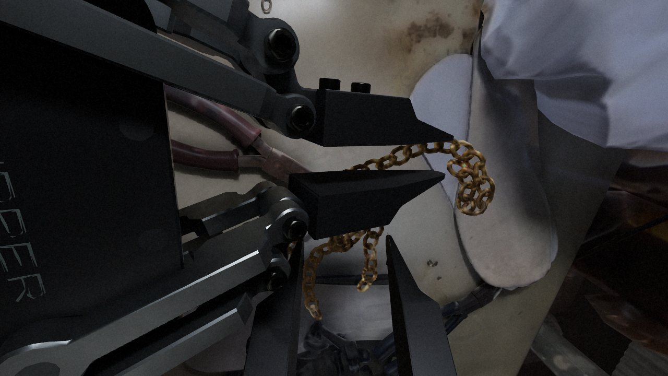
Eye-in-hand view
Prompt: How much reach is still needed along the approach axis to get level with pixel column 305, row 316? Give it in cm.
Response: Roughly 2.3 centimetres.

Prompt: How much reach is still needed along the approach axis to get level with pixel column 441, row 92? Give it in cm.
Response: Roughly 12.6 centimetres.

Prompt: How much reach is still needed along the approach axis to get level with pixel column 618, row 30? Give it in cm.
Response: Roughly 5.0 centimetres.

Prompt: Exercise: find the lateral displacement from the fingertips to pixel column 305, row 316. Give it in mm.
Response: 31 millimetres left, more or less.

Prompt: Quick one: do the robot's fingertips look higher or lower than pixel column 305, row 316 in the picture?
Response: In the picture, the robot's fingertips appear higher than pixel column 305, row 316.

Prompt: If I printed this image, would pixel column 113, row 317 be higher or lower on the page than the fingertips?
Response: Pixel column 113, row 317 is lower in the image.

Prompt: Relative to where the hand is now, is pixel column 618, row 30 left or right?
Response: Right, that's it.

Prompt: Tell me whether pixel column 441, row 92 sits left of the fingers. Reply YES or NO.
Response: NO

